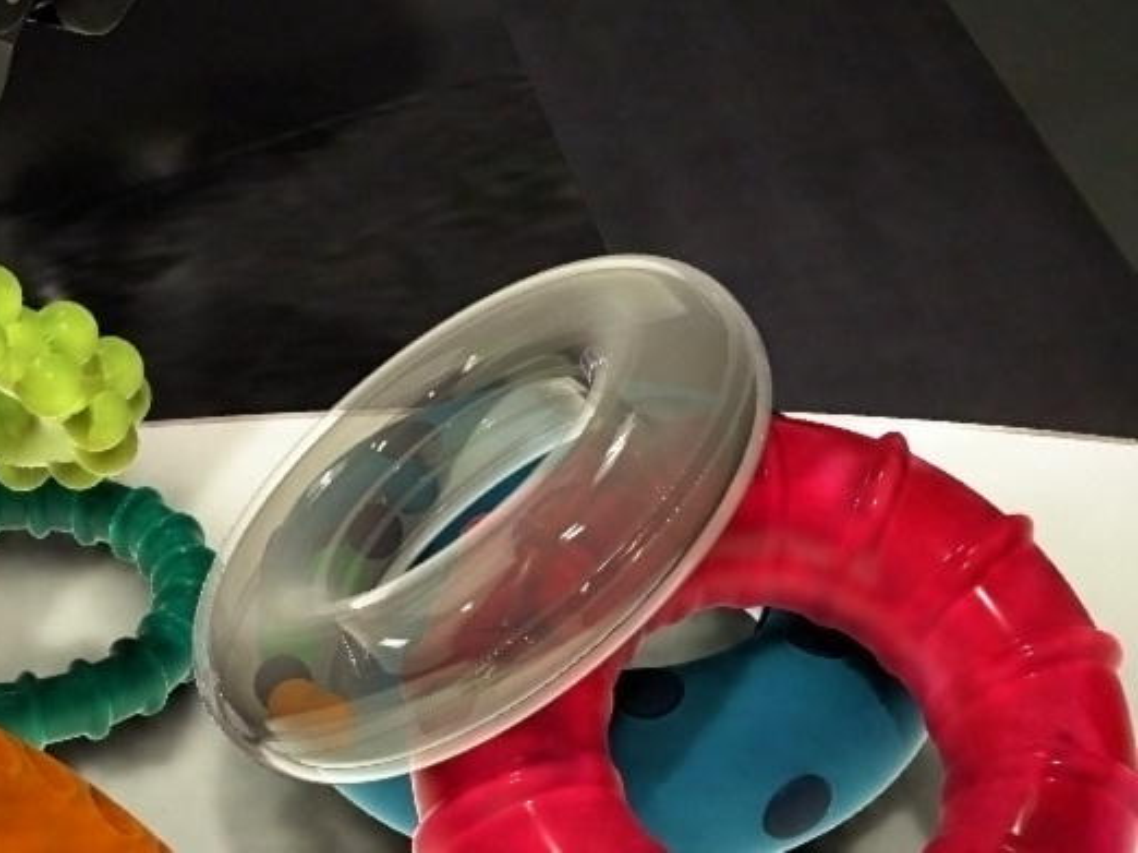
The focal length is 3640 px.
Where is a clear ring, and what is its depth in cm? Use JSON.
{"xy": [589, 522], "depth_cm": 42.1}
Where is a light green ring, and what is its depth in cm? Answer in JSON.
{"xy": [79, 437], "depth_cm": 43.3}
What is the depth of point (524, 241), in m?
0.82
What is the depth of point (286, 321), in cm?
79.7
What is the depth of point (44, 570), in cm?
54.5
